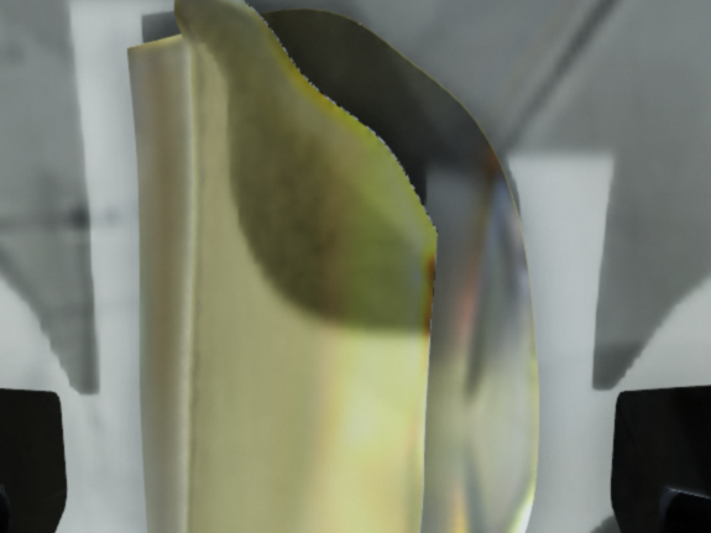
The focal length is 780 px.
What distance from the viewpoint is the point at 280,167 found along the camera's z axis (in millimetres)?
82

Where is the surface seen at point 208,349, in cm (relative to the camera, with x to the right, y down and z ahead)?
(-1.8, 1.0, 9.5)

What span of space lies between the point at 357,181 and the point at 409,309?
1.4 centimetres

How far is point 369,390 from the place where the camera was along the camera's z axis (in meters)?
0.082

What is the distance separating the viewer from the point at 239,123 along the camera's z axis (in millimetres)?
85

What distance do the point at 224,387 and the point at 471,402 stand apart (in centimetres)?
3.0

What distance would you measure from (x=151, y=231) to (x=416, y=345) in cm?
3.7

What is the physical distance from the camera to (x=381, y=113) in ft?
0.317

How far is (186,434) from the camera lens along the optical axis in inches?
3.94

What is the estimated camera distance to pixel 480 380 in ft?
0.308

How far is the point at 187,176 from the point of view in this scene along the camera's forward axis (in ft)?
0.314

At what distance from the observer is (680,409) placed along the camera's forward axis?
73 millimetres

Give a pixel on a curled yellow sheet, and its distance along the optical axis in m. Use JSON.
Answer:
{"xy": [362, 346], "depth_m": 0.081}

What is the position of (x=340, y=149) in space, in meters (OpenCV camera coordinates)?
(-0.001, -0.012, 0.077)
